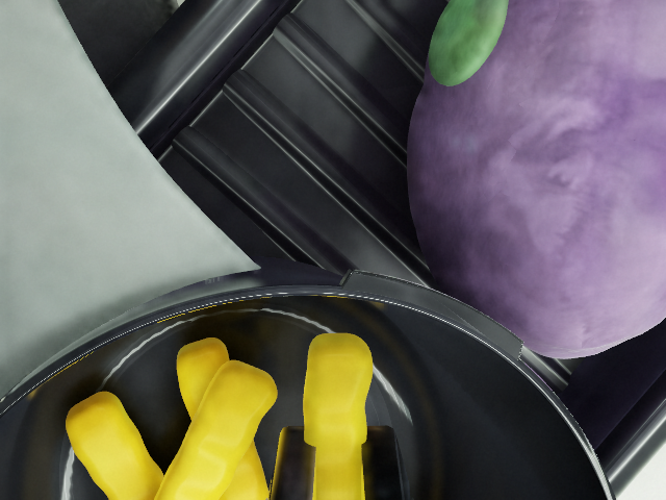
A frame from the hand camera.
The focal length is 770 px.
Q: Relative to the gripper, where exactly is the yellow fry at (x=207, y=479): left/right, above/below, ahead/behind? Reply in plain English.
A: Estimate: 2.7 centimetres to the left, 0.6 centimetres down and 0.9 centimetres forward.
